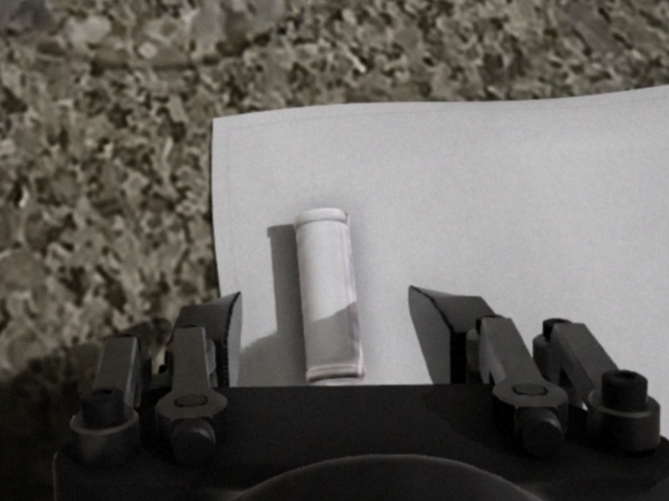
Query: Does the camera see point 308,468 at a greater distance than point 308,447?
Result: No.
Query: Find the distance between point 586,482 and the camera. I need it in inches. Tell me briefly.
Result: Looks like 4.7 inches.
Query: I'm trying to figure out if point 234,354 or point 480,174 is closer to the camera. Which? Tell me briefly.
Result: Point 234,354.
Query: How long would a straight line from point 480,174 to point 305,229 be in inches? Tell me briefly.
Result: ~2.6 inches
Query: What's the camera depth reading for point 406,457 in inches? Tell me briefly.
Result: Close to 3.9 inches.
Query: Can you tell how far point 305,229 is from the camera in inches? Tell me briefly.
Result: Looks like 10.3 inches.
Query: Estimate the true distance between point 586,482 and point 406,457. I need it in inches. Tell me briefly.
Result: About 1.3 inches.
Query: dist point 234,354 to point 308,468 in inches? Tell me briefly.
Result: Just about 4.1 inches.
